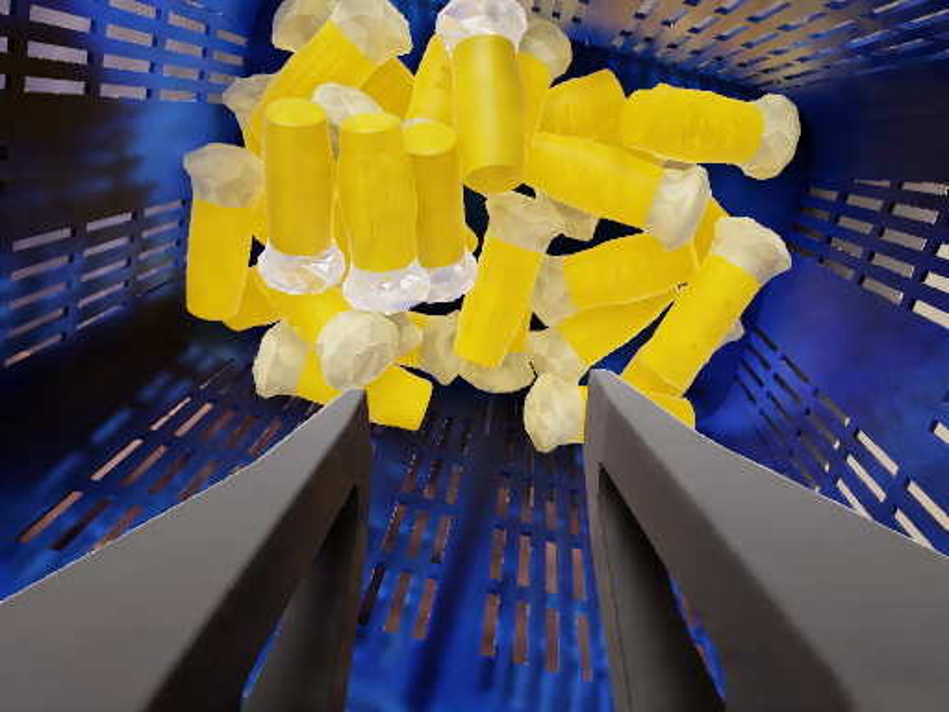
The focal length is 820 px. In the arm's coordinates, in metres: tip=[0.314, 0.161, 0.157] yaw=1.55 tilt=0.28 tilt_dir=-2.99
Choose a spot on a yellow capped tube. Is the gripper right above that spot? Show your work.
Yellow capped tube: at (694, 340)
Where the gripper would land: (498, 247)
Error right in the image ≈ 0.061 m
Error up in the image ≈ -0.027 m
Image right, in the arm's axes = (cos(yaw), sin(yaw)) = (cos(1.55), sin(1.55)) = (0.021, 1.000)
Image up, in the arm's axes = (-sin(yaw), cos(yaw)) = (-1.000, 0.021)
Move = error right × image right + error up × image up = 0.061 × (0.021, 1.000) + (-0.027) × (-1.000, 0.021) = (0.028, 0.060) m
Goal = tip + move = (0.314, 0.161) + (0.028, 0.060) = (0.342, 0.221) m
Distance to move = √(0.028² + 0.060²) = 0.066 m
Lined up (within 0.02 m)? 0.066 ≥ 0.02, so no
